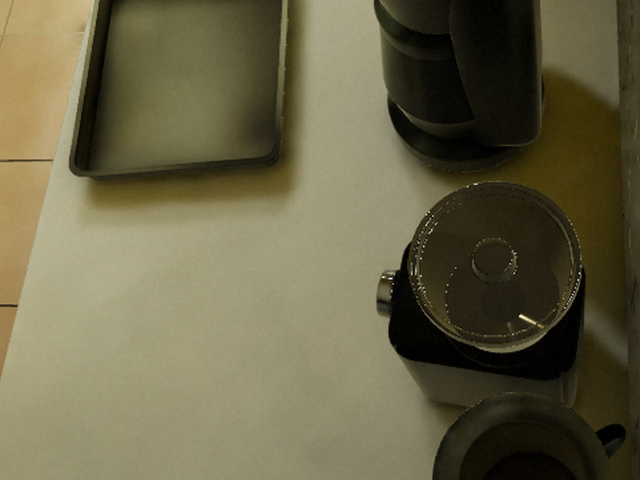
Query: How far would I have to move to get from the dark baking tray at (218, 108) to the coffee grinder at (457, 323) in a straight line?
Result: 0.523 m.
Query: Tell me if the dark baking tray at (218, 108) is nearer to the camera than 2.3 m. (yes/no)
Result: Yes.
Query: please estimate depth for the metal container at (515, 456)
Result: 0.872 m.
Query: What's the z-distance of the coffee grinder at (457, 323) from the camera?
Result: 0.668 m.
Query: How far does the spot at (305, 37) lie from the point of view of this shot?
Result: 1.107 m.
